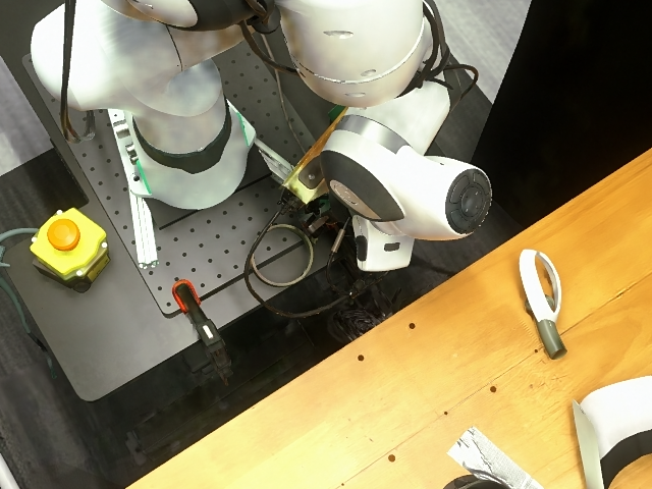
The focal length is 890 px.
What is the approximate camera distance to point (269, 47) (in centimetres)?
131.8

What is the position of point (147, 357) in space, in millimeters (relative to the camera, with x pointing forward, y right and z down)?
(1158, -234, 147)

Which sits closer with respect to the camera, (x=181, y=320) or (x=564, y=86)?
(x=181, y=320)

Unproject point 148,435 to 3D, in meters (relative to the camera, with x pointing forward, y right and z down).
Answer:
(1.860, -0.373, 0.401)

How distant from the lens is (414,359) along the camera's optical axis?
115.0 centimetres

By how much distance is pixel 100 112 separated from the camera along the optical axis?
1.27 m

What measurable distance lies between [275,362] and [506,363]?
0.85m

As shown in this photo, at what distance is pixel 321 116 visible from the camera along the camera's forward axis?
1289mm

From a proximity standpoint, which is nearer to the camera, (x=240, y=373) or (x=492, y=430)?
(x=492, y=430)

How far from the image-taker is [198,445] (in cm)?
110.5

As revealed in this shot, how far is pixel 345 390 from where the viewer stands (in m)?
1.13

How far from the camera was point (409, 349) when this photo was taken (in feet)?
3.79

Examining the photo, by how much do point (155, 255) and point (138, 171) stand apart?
0.393 ft

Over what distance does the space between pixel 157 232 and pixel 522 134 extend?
3.082 ft

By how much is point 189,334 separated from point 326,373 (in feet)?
0.62

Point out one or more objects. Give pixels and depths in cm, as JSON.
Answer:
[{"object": "wide hollow ring", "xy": [305, 272], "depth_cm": 117.7}, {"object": "stop button", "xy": [70, 257], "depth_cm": 114.0}]

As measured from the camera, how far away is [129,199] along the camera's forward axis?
1.20 m

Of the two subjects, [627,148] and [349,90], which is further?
[627,148]
